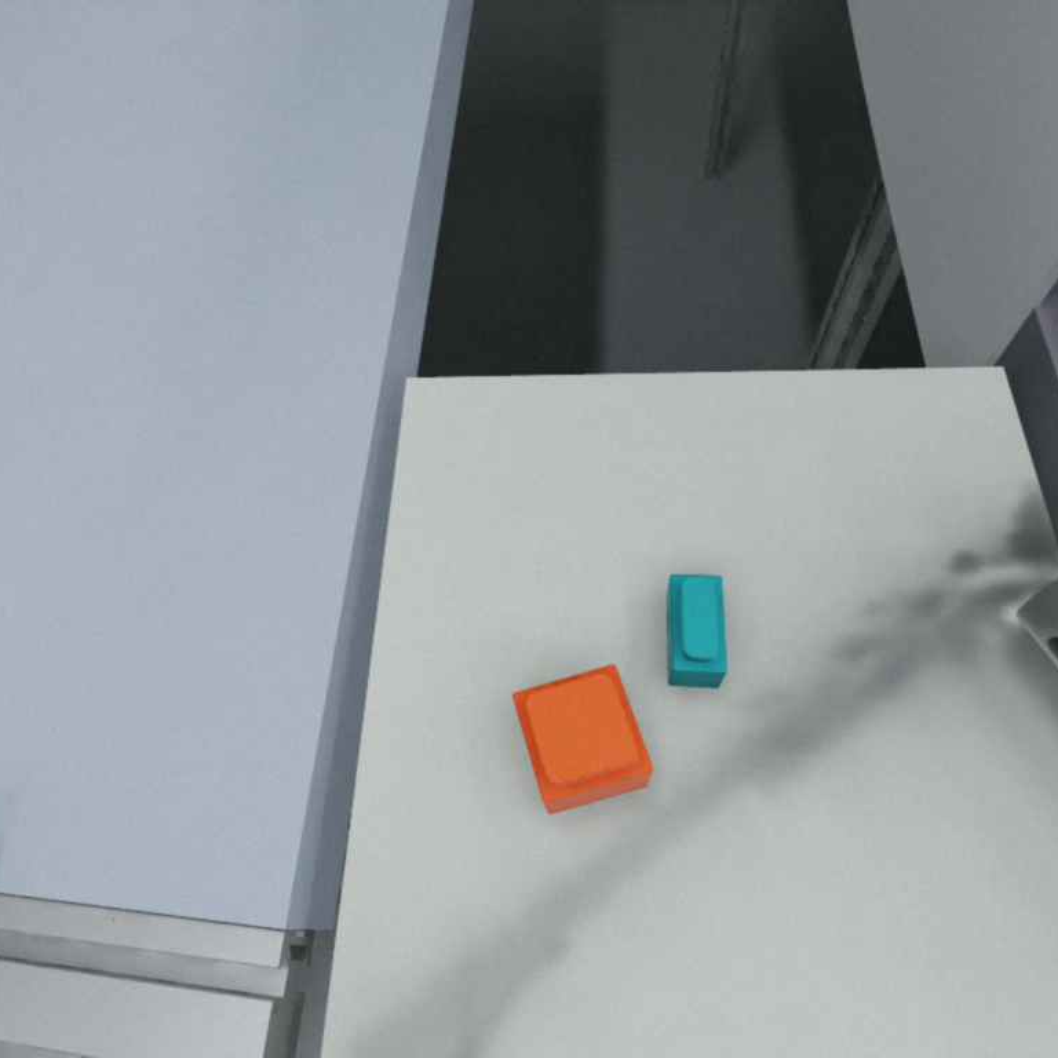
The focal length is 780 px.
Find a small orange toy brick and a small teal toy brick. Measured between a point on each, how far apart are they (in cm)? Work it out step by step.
Small orange toy brick: at (569, 761), depth ≈ 21.5 cm
Small teal toy brick: at (692, 655), depth ≈ 23.2 cm
Offset in the image plane ≈ 4.7 cm
Depth offset = 23.2 - 21.5 = 1.7 cm
Distance = √(offset in the image plane² + depth offset²) = √(4.7² + 1.7²) = 5.0 cm
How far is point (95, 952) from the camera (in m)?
0.26
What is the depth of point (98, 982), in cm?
24.6
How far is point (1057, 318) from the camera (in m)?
0.29
